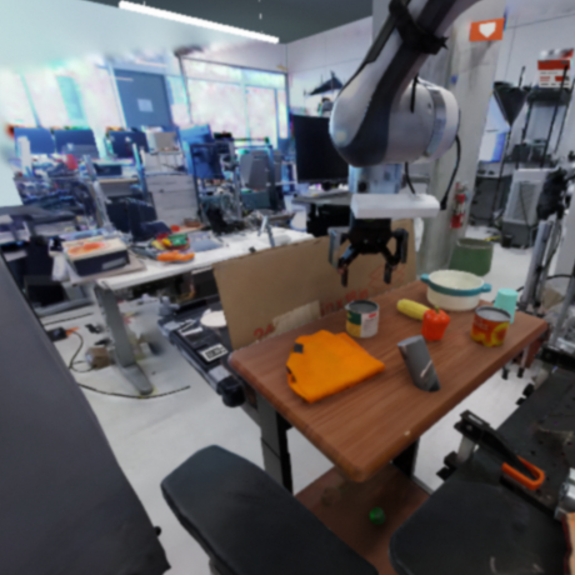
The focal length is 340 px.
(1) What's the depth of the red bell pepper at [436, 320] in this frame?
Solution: The red bell pepper at [436, 320] sits about 60.9cm away.
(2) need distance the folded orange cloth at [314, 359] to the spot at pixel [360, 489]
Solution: About 77.2cm.
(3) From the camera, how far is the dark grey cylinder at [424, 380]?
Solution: It's roughly 50.2cm from the lens.
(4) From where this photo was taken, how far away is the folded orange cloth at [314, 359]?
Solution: About 57.8cm.
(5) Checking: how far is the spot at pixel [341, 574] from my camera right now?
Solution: 26.5cm, roughly.
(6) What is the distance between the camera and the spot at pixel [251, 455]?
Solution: That's 134.3cm.
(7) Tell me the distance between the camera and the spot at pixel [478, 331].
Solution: The depth is 61.3cm.
